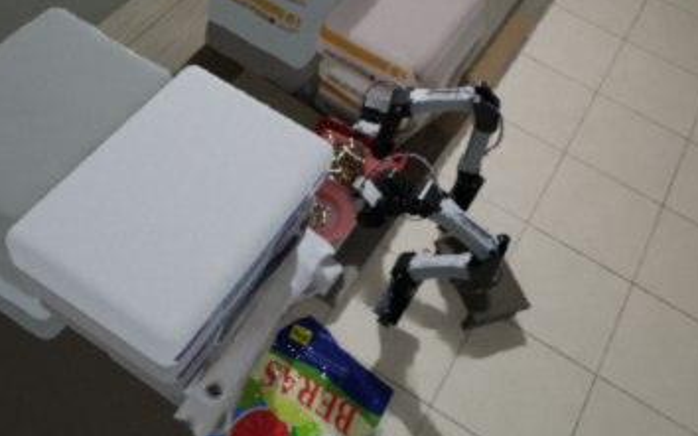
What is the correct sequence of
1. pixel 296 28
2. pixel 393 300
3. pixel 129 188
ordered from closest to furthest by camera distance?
pixel 129 188
pixel 393 300
pixel 296 28

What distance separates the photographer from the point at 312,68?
2705 mm

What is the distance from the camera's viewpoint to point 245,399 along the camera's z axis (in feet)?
6.974

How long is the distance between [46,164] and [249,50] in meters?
1.179

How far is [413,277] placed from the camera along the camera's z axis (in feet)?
6.881

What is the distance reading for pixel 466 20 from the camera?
8.408ft

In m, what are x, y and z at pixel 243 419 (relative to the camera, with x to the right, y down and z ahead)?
(-0.293, 0.558, 2.089)

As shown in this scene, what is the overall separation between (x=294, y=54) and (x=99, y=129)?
3.271 ft

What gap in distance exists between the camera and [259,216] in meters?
1.507

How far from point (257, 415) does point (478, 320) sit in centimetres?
72.9

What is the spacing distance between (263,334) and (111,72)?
76.8 cm

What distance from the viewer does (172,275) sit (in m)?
1.397

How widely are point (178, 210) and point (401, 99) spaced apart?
898 millimetres

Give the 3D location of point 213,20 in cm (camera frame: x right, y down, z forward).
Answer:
(-47.7, -69.8, 262.6)

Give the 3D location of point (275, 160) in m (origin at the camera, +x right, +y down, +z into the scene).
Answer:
(-0.157, -0.121, 1.591)

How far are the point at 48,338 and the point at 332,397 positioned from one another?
0.812 m

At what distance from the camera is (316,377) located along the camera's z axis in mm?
2210

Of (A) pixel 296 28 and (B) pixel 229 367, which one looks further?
(A) pixel 296 28

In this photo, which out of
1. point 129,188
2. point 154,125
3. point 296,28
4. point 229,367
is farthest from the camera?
point 296,28

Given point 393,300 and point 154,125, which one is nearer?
point 154,125

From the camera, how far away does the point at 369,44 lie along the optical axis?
2361 mm

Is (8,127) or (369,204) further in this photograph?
(369,204)

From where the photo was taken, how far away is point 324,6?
2409 millimetres
